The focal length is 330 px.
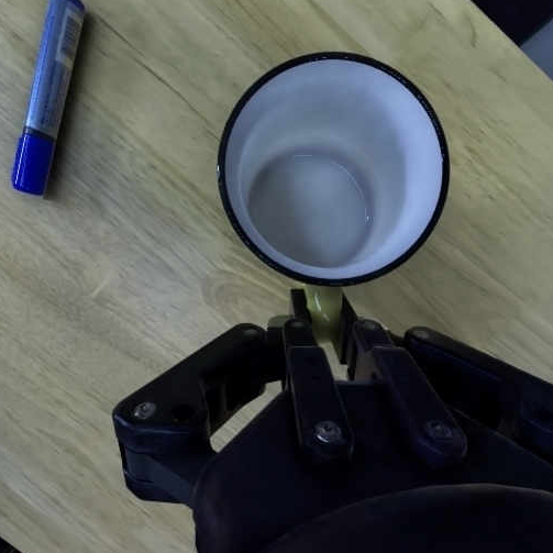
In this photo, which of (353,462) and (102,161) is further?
(102,161)

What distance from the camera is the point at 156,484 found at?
81 millimetres

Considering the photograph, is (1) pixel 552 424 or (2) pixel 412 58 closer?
(1) pixel 552 424

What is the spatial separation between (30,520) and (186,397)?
271mm

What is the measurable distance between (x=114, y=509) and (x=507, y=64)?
16.76 inches

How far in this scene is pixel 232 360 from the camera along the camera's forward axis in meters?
0.107

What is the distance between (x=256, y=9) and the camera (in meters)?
0.224

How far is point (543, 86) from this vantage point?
228 mm

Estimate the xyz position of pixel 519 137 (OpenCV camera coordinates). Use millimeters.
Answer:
(169, -96, 230)

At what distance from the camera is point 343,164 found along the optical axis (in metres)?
0.212

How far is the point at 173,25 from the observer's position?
0.224m

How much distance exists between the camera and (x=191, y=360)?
10.2 cm

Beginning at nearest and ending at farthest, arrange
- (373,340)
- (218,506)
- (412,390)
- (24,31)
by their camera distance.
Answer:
(218,506)
(412,390)
(373,340)
(24,31)

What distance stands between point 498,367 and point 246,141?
0.129 metres

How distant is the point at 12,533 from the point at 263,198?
1.025ft

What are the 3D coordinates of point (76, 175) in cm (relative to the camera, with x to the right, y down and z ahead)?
(-13.8, -6.9, 22.8)

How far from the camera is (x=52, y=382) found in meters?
0.235
